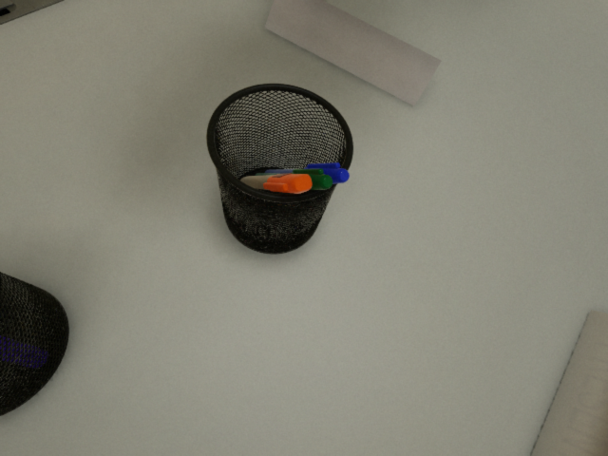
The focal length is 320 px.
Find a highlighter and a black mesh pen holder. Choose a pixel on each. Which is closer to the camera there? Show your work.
Highlighter: pixel (304, 182), depth ≈ 16.1 cm
Black mesh pen holder: pixel (283, 223), depth ≈ 21.0 cm
Compare the depths: 16.1 < 21.0
Answer: highlighter
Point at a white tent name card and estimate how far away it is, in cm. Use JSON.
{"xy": [374, 55], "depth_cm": 35.4}
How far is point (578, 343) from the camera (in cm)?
26.9
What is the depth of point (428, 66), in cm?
34.2
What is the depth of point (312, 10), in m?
0.36
